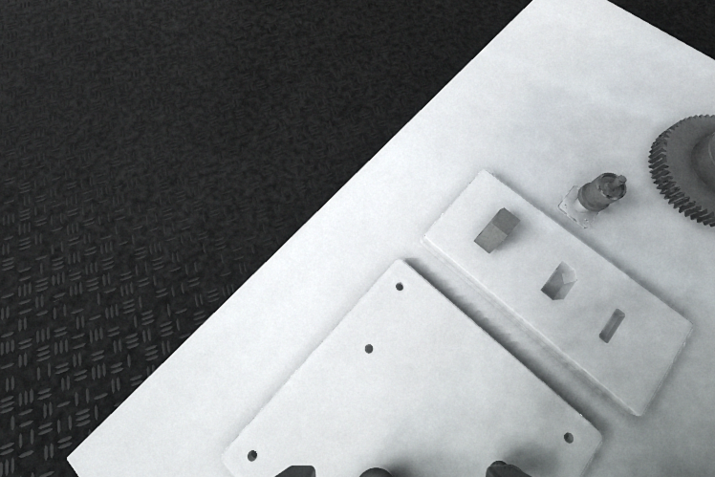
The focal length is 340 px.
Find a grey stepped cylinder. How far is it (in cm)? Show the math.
Pixel: (601, 188)
Edge pixels: (582, 204), (624, 177)
Apparent size = sqrt((624 - 582)**2 + (204 - 177)**2) = 50 px
Real size ~ 2.3 cm
Distance from the camera = focal length * real size / apparent size = 340 * 2.3 / 50 = 15.6 cm
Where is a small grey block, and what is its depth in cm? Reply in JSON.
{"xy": [507, 221], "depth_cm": 15.1}
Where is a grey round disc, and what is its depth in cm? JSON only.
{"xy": [708, 146], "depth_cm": 16.8}
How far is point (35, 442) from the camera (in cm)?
15.2
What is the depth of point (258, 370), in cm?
15.4
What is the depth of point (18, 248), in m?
0.180
